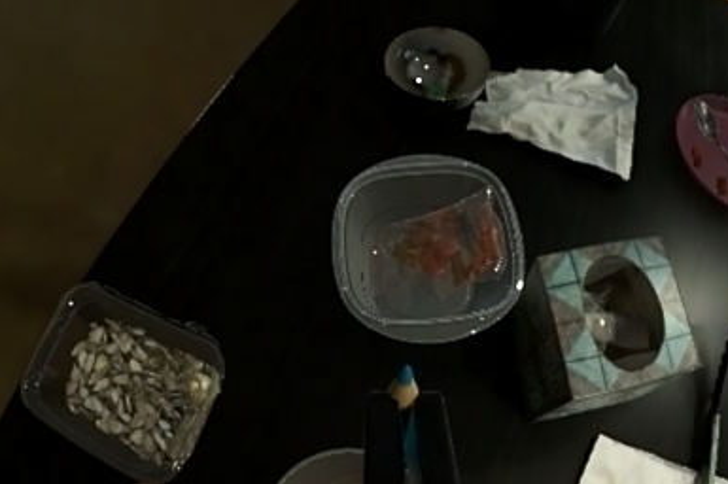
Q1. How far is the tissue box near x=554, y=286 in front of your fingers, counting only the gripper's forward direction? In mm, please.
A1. 218 millimeters

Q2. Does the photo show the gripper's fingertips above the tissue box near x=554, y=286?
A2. No

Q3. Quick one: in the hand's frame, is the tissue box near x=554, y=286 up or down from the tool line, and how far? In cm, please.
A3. Down 11.0 centimeters

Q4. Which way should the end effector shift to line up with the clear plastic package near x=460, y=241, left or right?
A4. Right

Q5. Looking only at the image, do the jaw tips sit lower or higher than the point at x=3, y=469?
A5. Higher

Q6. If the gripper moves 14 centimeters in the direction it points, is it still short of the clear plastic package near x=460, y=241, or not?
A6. Yes

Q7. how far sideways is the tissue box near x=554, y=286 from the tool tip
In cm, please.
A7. Right 13.2 centimeters

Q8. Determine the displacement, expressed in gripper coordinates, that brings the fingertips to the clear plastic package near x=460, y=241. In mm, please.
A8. Right 77 millimeters / down 119 millimeters / forward 307 millimeters

